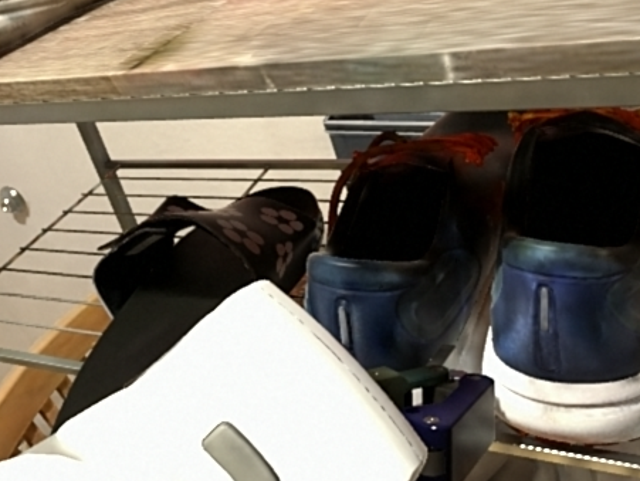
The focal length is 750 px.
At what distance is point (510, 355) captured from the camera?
36.2cm

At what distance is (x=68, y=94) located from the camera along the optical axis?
1.168 ft

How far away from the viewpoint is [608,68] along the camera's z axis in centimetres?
25.0

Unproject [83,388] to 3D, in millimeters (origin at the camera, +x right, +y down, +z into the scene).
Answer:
(-145, 90, 453)

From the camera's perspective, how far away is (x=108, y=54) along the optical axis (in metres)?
0.365

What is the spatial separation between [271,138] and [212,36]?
82.8 cm

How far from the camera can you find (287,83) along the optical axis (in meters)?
0.303

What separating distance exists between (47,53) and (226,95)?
133 millimetres

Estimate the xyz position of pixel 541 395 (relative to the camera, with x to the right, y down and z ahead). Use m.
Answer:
(0.104, 0.073, 0.356)

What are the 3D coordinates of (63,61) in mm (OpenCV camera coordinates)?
(-129, -89, 374)

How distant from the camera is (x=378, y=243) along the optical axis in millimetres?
518

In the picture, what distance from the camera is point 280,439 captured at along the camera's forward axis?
0.178 metres

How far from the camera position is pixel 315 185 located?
119.7cm

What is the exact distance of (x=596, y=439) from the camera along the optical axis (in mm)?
358
